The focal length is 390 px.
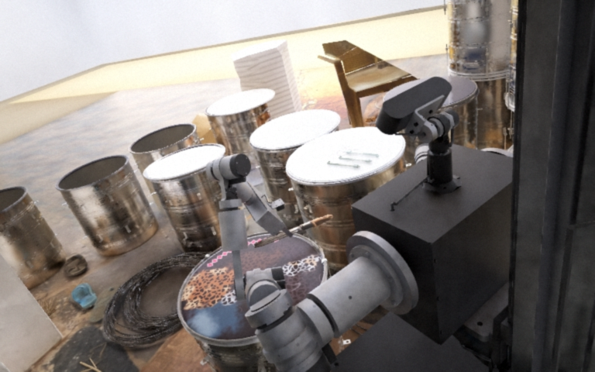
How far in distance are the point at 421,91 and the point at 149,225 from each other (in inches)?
78.74

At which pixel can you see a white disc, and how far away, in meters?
(309, 156), 1.627 meters

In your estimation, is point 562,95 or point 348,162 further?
point 348,162

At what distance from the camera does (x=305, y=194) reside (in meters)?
1.476

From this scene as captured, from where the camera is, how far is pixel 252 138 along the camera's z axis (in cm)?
201.1

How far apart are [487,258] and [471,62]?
1651 millimetres

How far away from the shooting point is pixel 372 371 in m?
0.898

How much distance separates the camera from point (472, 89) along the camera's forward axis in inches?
74.46

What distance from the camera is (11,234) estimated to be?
2022 mm

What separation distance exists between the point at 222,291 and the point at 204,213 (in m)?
0.904

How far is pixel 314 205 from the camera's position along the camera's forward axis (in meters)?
1.471

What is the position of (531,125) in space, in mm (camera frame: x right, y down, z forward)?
(271, -69, 456)

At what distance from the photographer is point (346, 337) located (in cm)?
138.6

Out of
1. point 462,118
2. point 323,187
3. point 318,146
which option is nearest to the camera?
point 323,187

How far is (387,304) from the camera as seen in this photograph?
2.219 ft

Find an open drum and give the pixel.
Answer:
(110,220)

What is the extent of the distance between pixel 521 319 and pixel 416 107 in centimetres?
36.9

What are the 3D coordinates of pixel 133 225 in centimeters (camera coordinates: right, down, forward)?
(-92.0, 22.4, 221.6)

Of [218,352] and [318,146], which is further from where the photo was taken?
[318,146]
